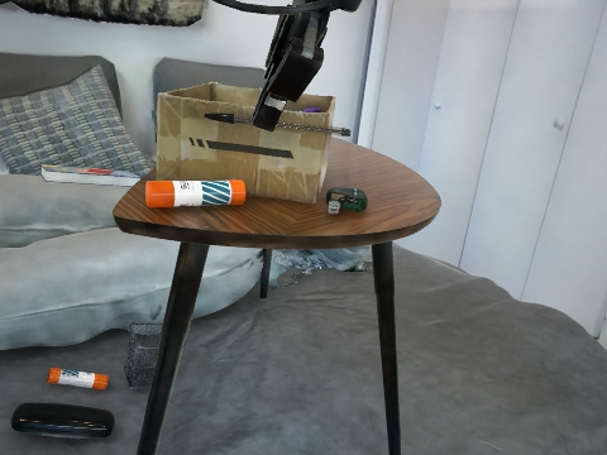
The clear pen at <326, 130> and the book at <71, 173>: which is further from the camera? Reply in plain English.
The book is deeper.
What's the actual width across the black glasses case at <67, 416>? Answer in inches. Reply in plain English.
Approximately 2.3 in.
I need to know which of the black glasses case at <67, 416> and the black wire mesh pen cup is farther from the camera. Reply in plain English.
The farther one is the black wire mesh pen cup.
